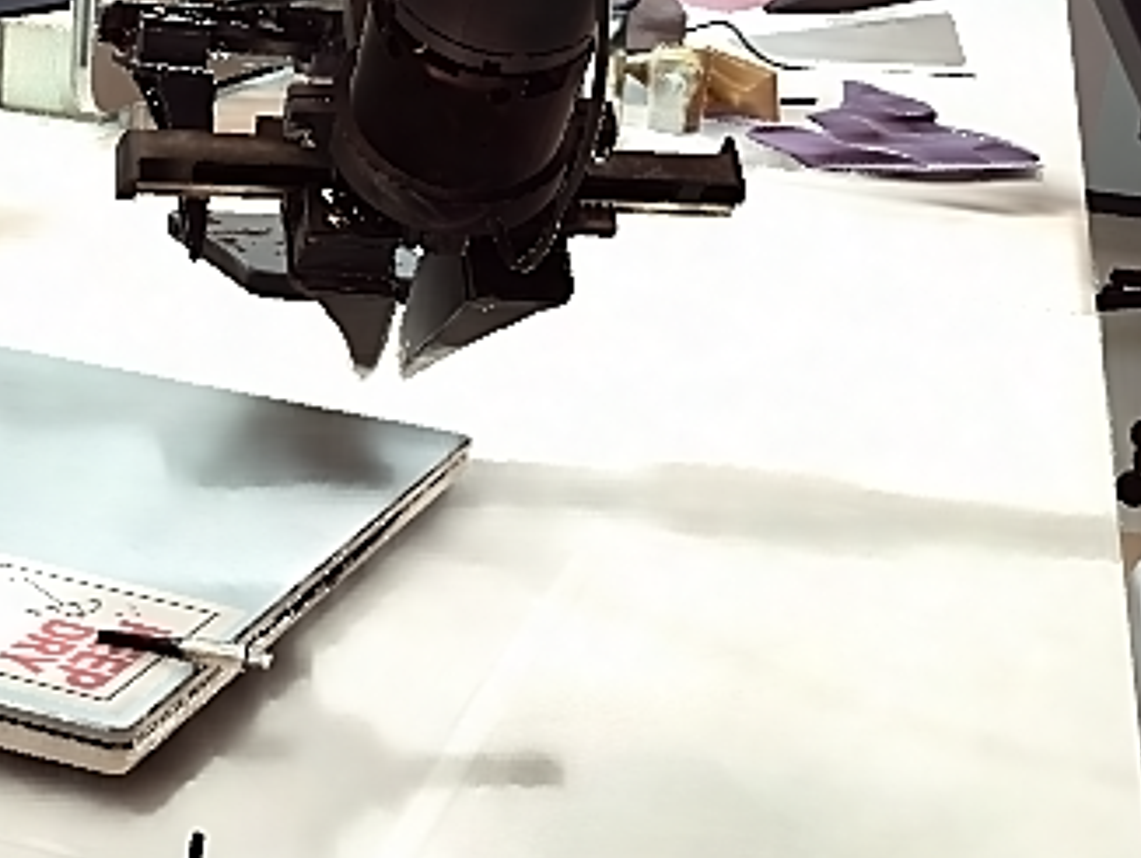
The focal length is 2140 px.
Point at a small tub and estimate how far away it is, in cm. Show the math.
Position in the image: (691, 71)
Edge pixels: (675, 135), (683, 45)
Size in pixels = √((683 − 675)² + (135 − 45)²) = 90 px
Actual size ≈ 7.5 cm
Distance = focal length × actual size / size in pixels = 2140 × 7.5 / 90 = 178.3 cm
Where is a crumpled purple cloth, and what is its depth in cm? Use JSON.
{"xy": [883, 134], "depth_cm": 178.2}
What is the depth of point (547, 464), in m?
0.91
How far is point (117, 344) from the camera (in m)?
1.03
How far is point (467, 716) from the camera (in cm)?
65.3
